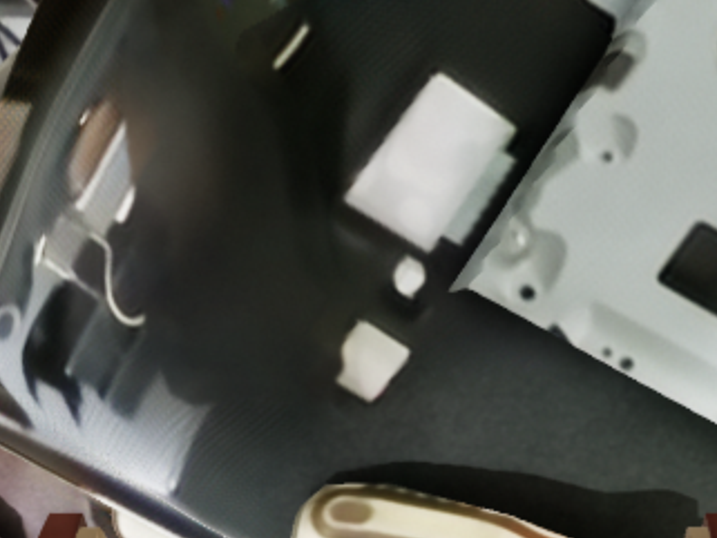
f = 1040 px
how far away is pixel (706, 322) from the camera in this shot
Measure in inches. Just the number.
10.5
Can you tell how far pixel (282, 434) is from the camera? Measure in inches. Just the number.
11.9
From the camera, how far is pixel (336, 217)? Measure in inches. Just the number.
11.0
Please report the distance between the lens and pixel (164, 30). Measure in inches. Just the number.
10.5
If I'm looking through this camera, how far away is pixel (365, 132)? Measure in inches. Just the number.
10.7
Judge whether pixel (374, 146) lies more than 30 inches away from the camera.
No.
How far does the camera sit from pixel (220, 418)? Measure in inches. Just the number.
11.9
